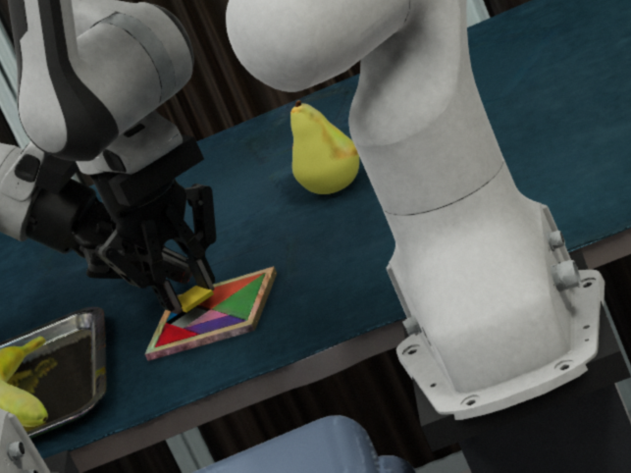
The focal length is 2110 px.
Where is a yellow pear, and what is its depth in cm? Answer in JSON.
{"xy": [327, 174], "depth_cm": 226.7}
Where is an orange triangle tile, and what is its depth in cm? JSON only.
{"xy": [212, 302], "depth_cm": 214.4}
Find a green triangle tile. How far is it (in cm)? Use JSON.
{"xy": [231, 307], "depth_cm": 211.3}
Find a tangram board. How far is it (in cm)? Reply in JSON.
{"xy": [200, 340], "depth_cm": 207.8}
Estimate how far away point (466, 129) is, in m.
1.718
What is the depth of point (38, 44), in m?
1.874
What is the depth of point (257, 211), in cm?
234.5
